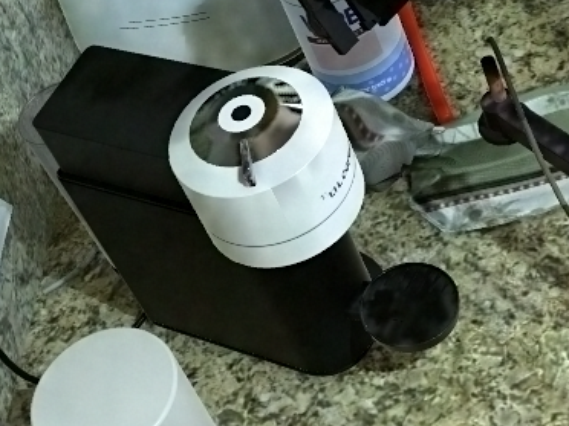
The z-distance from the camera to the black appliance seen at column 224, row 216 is 4.0 feet.
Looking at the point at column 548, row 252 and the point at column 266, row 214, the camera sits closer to the point at column 266, row 214.
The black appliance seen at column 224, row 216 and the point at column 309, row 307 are 0.5 feet apart.
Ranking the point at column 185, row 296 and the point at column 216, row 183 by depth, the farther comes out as the point at column 185, row 296.
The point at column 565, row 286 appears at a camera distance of 4.6 feet.
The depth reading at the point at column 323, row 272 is 4.4 feet.
